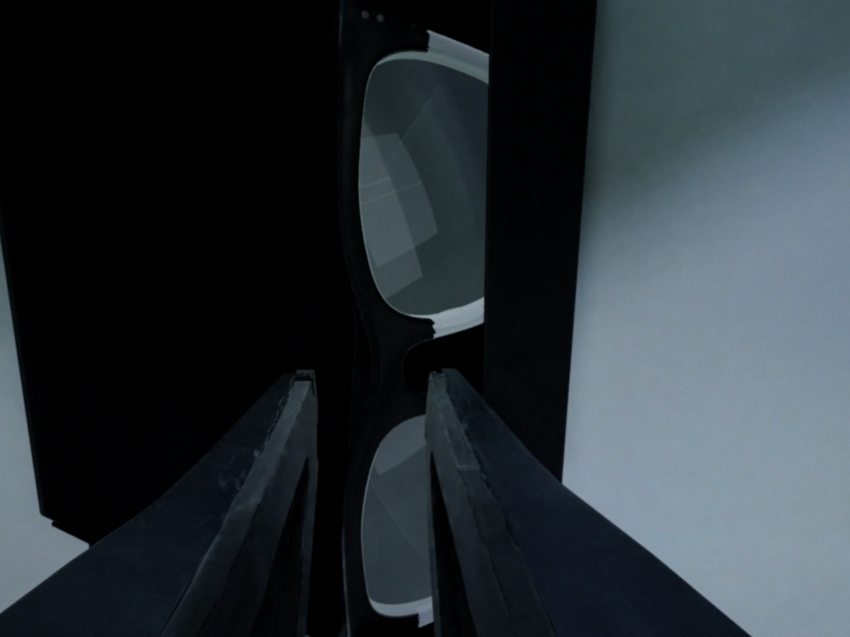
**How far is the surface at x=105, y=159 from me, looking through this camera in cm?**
approximately 9.6 centimetres

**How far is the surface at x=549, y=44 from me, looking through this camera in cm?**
approximately 8.6 centimetres

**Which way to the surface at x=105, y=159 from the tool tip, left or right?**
left

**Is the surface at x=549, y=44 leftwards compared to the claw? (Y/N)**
N

